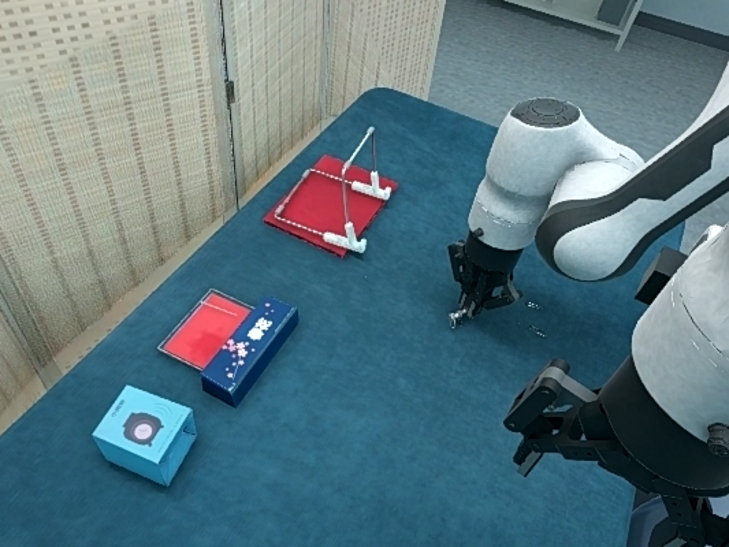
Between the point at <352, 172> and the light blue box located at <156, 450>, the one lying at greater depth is the point at <352, 172>.
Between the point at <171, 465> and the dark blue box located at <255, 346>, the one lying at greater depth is the dark blue box located at <255, 346>.
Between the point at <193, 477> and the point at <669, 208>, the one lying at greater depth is the point at <193, 477>.
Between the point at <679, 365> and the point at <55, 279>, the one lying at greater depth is the point at <55, 279>.
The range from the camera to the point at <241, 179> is 125cm.
